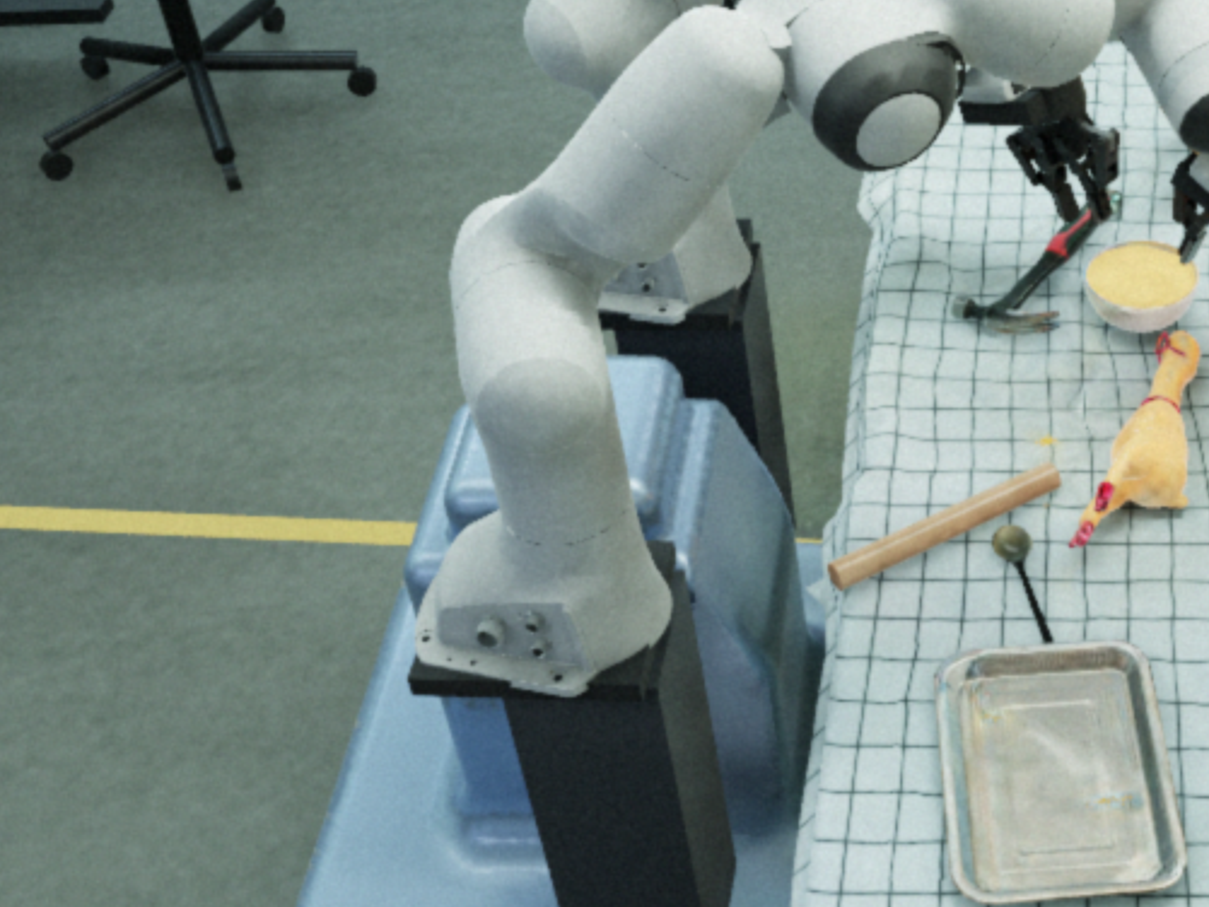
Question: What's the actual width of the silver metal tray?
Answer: Around 0.18 meters.

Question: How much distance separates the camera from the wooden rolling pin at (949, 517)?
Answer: Around 1.81 meters.

